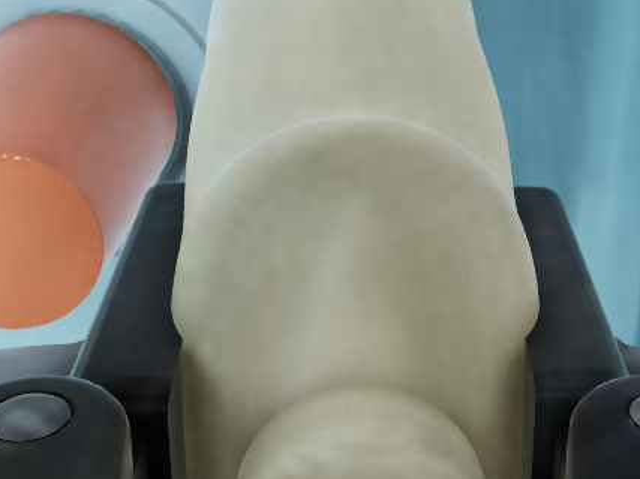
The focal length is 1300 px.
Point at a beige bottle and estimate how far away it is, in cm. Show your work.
Position in the image: (375, 113)
Opposite edges: (181, 240), (527, 240)
Span in pixels = 527 - 181 = 346 px
True span: about 2.4 cm
Depth = focal length * true span / span in pixels = 1300 * 2.4 / 346 = 9.0 cm
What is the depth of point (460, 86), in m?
0.107
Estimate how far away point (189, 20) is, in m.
0.237
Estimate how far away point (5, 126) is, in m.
0.198
